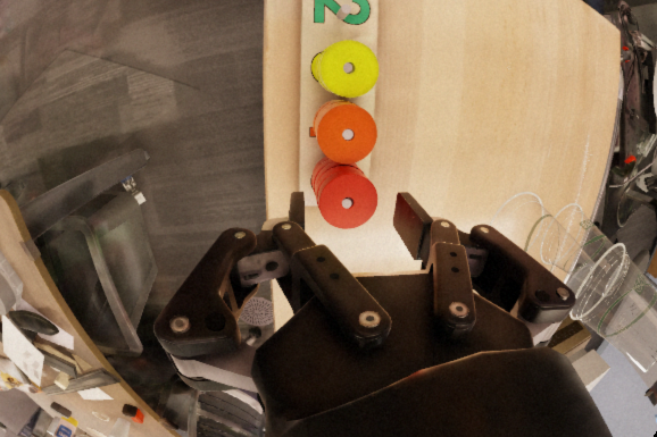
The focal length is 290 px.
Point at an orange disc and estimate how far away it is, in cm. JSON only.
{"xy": [329, 144], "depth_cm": 16.9}
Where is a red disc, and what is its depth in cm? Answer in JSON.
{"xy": [329, 187], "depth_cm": 17.0}
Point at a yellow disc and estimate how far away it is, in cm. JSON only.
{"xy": [366, 72], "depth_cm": 16.1}
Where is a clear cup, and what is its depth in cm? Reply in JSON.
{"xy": [609, 300], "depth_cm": 13.8}
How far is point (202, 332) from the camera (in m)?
0.063
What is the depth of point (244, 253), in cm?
10.2
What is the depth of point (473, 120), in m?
0.218
